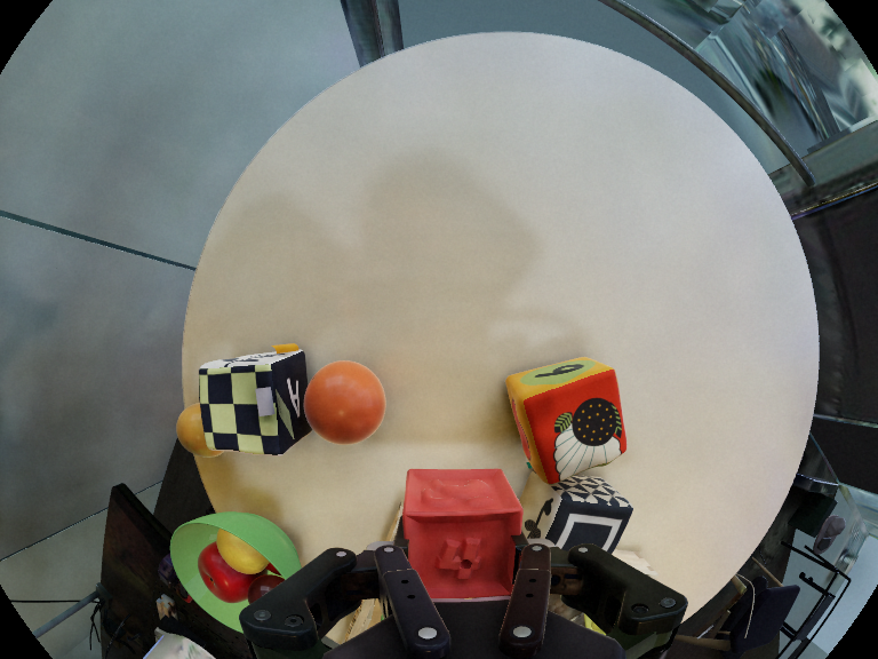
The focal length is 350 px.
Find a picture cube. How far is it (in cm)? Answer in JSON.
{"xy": [558, 415], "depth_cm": 23.9}
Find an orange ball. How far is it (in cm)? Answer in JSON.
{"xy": [332, 405], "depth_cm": 24.9}
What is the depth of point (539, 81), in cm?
32.8
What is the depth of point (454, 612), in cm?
8.4
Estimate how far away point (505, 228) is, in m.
0.325
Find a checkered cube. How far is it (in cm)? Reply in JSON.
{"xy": [266, 413], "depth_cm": 23.5}
